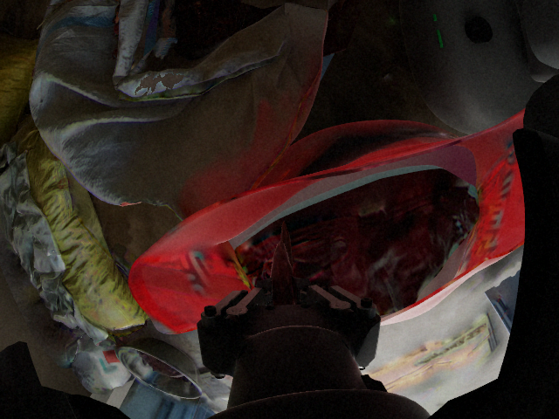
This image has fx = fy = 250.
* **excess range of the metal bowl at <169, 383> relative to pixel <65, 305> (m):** 0.580
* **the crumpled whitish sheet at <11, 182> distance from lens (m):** 0.647
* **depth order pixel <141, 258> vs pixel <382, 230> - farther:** pixel <382, 230>
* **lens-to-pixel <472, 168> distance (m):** 0.330
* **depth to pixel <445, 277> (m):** 0.425
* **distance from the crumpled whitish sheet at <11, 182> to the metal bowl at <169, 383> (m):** 1.705
